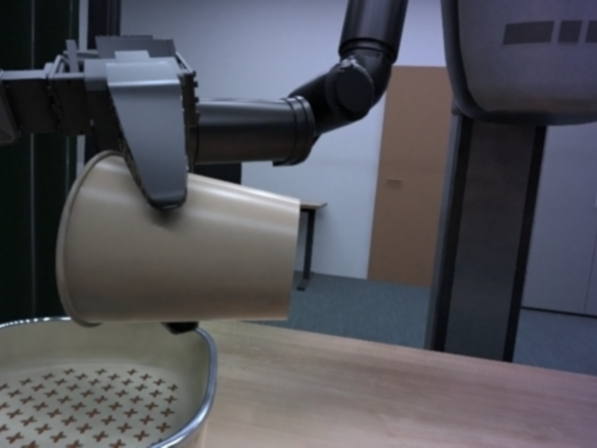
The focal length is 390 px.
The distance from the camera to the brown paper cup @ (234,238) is 14.2 centimetres.
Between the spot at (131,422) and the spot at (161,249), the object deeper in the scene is the spot at (131,422).
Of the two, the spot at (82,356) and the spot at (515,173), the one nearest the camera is the spot at (82,356).
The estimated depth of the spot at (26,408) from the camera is 20.0 centimetres.
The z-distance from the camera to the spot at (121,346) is 25.8 centimetres.
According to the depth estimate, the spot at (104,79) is 21.4 centimetres from the camera.
